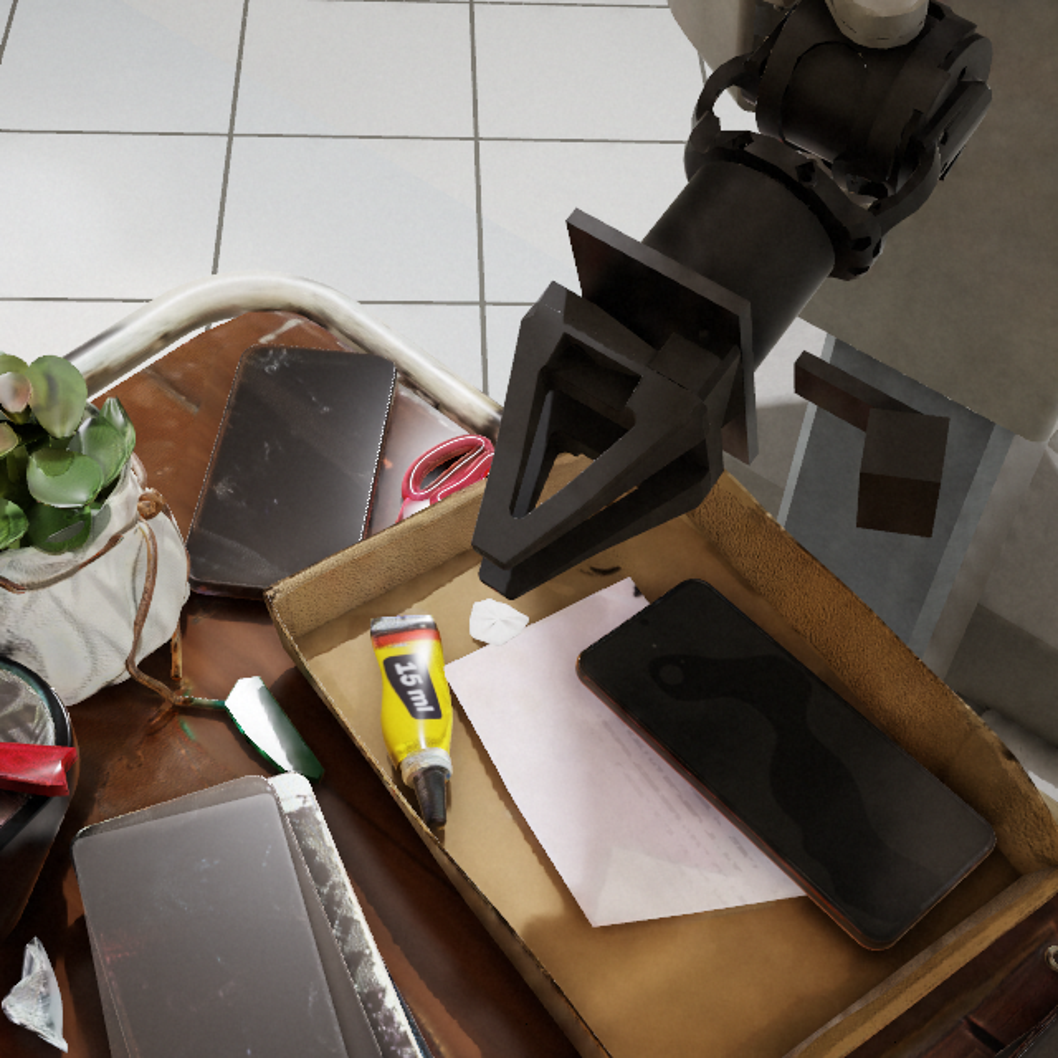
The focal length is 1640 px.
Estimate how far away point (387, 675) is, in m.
0.657
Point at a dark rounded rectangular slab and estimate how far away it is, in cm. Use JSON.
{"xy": [237, 949], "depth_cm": 56.4}
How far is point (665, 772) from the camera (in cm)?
64.3
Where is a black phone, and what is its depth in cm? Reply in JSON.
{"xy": [848, 850], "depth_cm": 61.7}
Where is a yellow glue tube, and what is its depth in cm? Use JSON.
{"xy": [399, 658], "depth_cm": 66.1}
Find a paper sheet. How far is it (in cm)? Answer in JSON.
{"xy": [534, 700], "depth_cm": 65.8}
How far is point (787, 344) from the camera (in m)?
1.332
